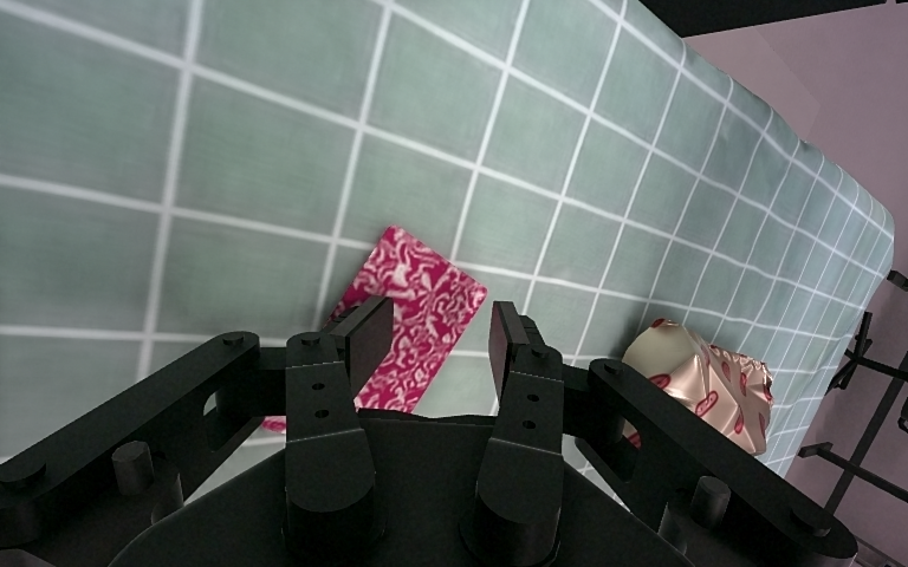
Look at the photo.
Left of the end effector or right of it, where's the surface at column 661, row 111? right
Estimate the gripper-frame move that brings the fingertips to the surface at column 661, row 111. right by 0.106 m, then up by 0.078 m, then forward by 0.080 m
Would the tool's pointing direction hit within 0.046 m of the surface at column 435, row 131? no
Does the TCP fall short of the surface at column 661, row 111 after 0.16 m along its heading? no
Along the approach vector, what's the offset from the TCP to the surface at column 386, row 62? roughly 0.009 m
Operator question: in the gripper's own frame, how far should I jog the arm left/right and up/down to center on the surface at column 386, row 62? left by 0.016 m, then up by 0.088 m
